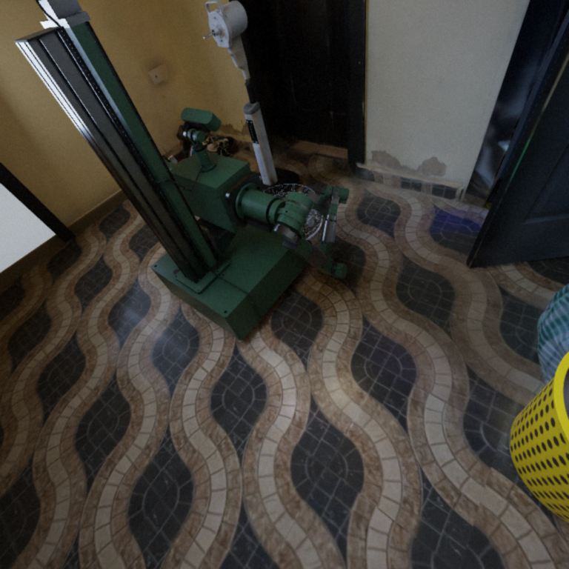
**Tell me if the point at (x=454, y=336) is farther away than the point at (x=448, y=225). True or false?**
false

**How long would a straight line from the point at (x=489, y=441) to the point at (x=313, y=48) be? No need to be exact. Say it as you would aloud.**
eighty-two inches

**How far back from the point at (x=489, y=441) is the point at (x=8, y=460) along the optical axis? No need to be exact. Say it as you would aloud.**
ten inches

